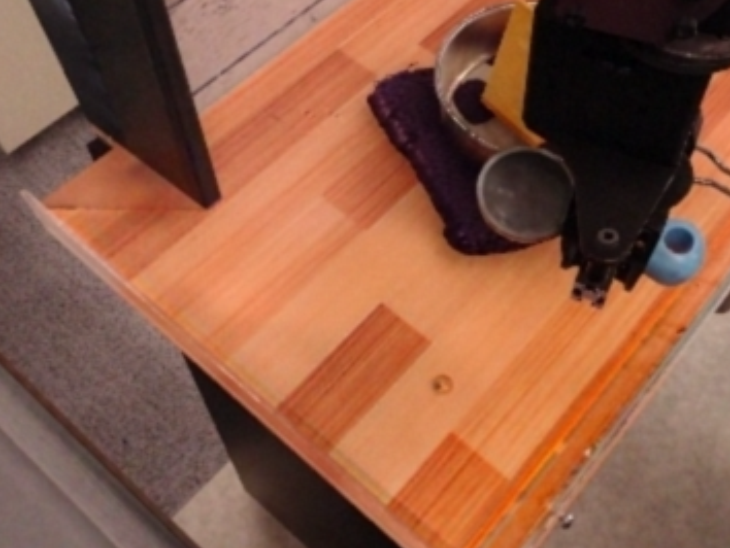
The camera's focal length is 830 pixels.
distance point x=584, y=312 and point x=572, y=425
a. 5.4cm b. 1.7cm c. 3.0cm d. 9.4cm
a
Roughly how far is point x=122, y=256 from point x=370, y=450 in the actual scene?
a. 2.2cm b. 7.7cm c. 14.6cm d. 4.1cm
c
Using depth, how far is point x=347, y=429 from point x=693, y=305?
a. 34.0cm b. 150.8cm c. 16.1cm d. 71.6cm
c
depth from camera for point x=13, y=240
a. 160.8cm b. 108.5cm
b
